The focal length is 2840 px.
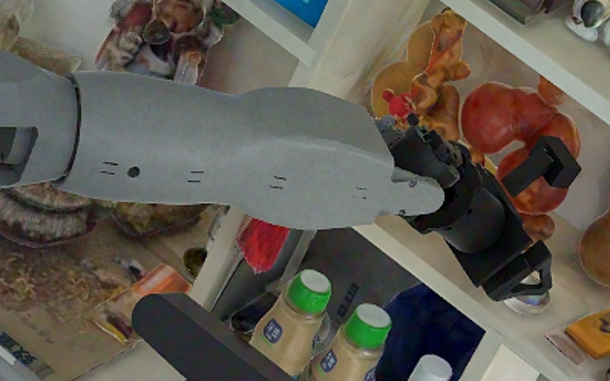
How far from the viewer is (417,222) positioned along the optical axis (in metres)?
2.480

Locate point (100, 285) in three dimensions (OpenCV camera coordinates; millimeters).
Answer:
(-203, 94, 2819)

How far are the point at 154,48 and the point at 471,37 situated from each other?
13.49 inches

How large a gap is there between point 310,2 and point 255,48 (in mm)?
280

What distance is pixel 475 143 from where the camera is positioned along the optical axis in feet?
8.704

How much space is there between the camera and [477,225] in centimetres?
248.4

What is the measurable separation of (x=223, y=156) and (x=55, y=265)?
537 millimetres

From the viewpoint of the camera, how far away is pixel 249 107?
2.350m

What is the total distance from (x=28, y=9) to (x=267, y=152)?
738mm

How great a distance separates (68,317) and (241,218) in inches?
7.87

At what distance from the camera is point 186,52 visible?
2.870 m

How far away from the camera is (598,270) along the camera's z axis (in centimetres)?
267.3

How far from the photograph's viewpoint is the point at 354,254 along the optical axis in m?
2.879

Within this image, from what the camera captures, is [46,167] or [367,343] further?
[367,343]

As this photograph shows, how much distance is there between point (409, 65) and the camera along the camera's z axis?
271.1 cm

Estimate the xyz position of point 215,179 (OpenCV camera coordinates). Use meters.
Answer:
(-0.073, -0.009, 2.324)

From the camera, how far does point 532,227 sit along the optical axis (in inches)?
104.94

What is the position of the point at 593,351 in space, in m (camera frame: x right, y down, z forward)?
(0.264, 0.147, 2.595)

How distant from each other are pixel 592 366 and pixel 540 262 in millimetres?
137
